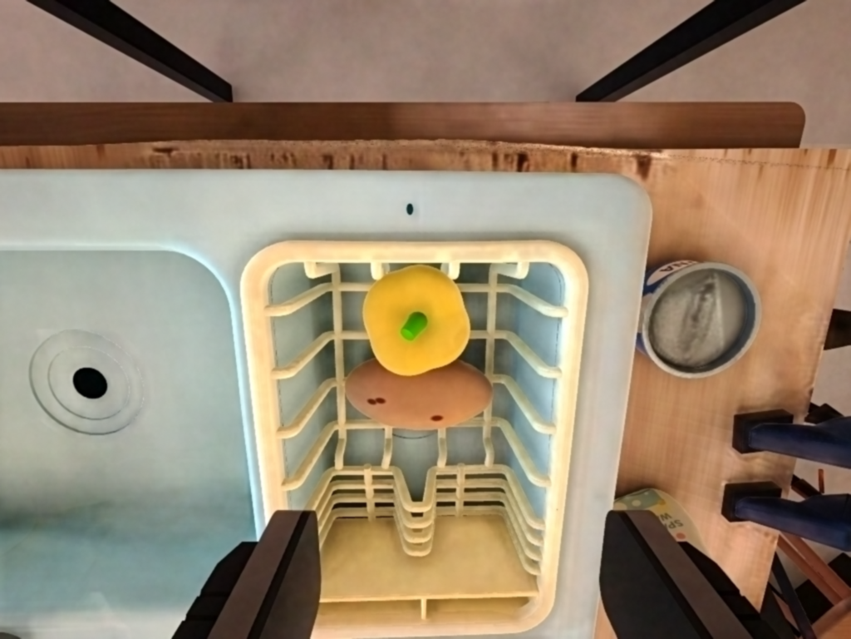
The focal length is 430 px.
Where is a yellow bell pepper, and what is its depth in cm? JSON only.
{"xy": [412, 327], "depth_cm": 15.8}
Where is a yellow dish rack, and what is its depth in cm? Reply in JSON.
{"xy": [499, 575], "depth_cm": 20.8}
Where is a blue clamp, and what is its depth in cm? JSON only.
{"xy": [776, 423], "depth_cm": 26.5}
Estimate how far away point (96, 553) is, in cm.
23.3
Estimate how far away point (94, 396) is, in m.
0.26
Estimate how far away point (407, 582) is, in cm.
20.5
